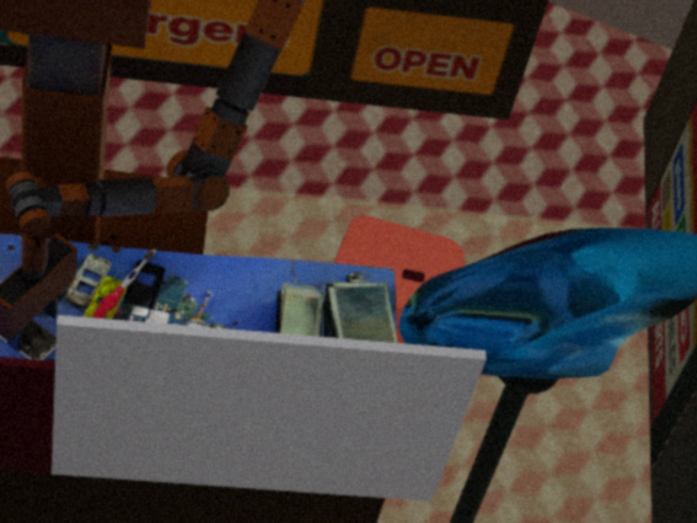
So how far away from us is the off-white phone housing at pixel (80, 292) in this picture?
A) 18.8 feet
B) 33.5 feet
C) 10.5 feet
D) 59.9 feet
C
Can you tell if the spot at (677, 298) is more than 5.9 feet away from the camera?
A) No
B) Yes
B
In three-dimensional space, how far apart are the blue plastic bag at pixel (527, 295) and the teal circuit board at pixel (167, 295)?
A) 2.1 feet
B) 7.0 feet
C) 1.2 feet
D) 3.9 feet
A
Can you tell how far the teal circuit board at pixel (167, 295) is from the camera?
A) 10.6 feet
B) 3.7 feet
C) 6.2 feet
A
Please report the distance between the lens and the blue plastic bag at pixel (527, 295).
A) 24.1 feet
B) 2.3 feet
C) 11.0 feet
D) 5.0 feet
C
